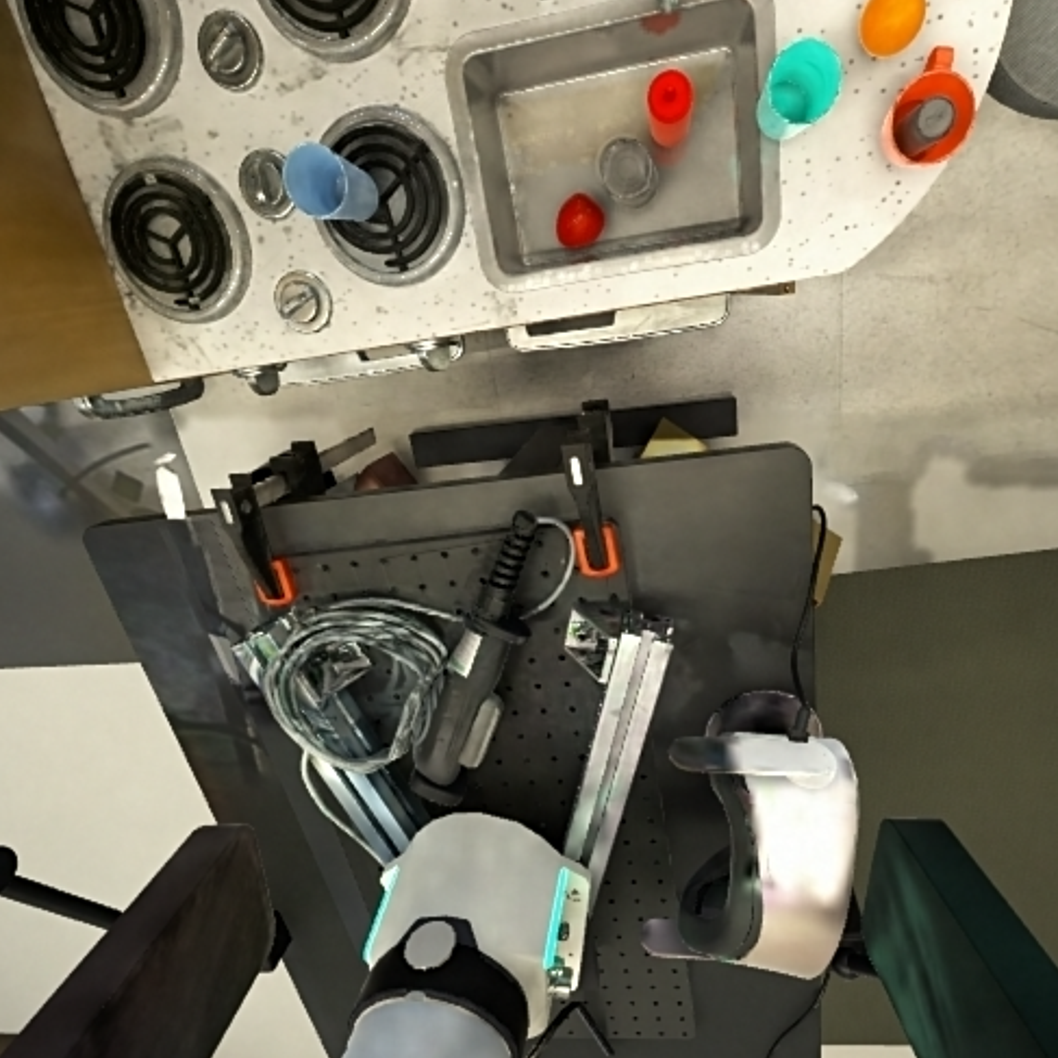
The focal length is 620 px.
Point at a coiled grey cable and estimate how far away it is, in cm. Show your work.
Location: (281, 709)
Edges: (314, 755), (389, 603)
Span in the image = √((389 - 314)² + (755 - 603)²) = 169 px
Actual span ≈ 14.4 cm
Distance from the camera = focal length · actual span / span in the image = 620 · 14.4 / 169 = 52.8 cm
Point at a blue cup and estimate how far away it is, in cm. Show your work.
Location: (313, 183)
Edges: (308, 217), (346, 161)
Span in the image = √((346 - 308)² + (217 - 161)²) = 68 px
Actual span ≈ 4.9 cm
Distance from the camera = focal length · actual span / span in the image = 620 · 4.9 / 68 = 44.7 cm
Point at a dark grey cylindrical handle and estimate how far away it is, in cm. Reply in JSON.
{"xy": [446, 720], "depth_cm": 49.3}
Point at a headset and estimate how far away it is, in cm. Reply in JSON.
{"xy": [770, 781], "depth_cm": 38.2}
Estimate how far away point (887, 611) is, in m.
1.21
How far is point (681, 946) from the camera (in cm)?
46.2
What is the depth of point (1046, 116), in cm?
55.9
